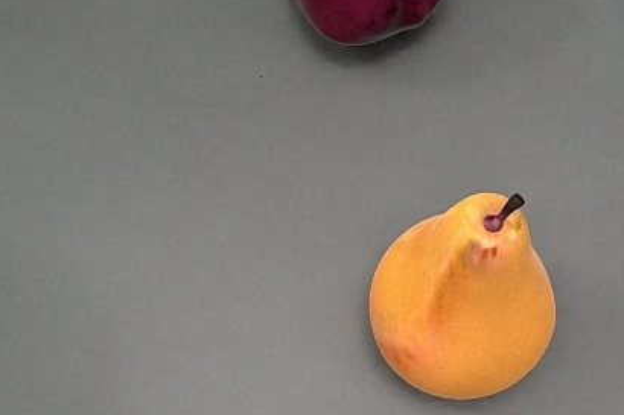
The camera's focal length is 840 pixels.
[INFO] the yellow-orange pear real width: 68 millimetres
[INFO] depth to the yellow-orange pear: 294 millimetres
